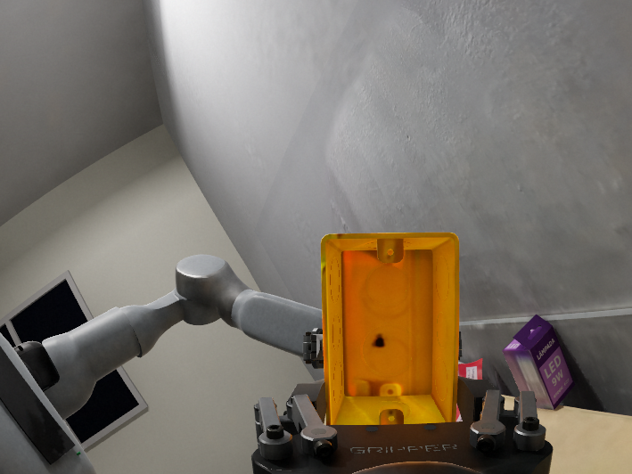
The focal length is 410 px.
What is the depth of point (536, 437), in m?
0.106
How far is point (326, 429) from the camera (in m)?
0.119
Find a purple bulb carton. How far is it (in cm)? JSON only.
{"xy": [543, 376], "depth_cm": 50.5}
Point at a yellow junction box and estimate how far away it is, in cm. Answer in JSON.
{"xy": [380, 283], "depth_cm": 23.9}
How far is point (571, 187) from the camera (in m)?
0.397
